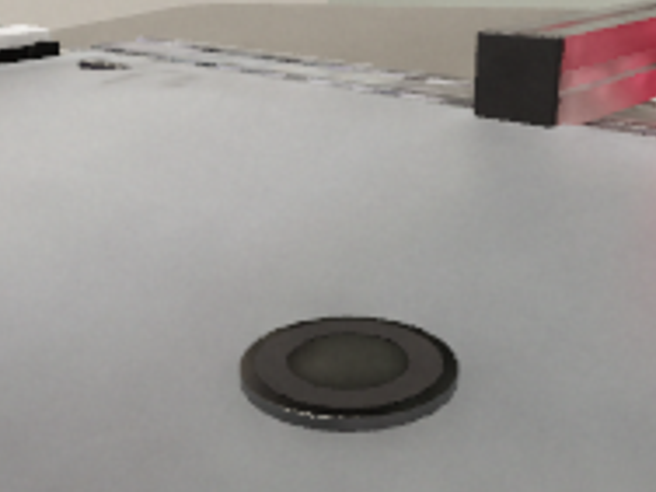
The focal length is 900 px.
<question>If I'm looking through this camera, how far away is pixel (x=420, y=294)?</question>
<answer>approximately 16.7cm</answer>
<question>Depth comparison between the small round disc at pixel (x=416, y=375) and pixel (x=47, y=137): which is farther?</question>
<answer>pixel (x=47, y=137)</answer>
<question>Any idea how far pixel (x=340, y=246) is from the small round disc at pixel (x=416, y=375)?</question>
<answer>approximately 6.2cm</answer>
<question>What's the depth to pixel (x=270, y=350)?</question>
<answer>approximately 14.2cm</answer>
<question>Depth reading at pixel (x=469, y=294)?</question>
<answer>approximately 16.7cm</answer>
<question>Check whether the distance from the camera to pixel (x=340, y=246) is below 30cm. True or false?</question>
<answer>true</answer>
<question>Give me the depth of pixel (x=232, y=291).</question>
<answer>approximately 17.1cm</answer>
<question>How much distance separates the camera from pixel (x=643, y=22)?</question>
<answer>approximately 31.8cm</answer>
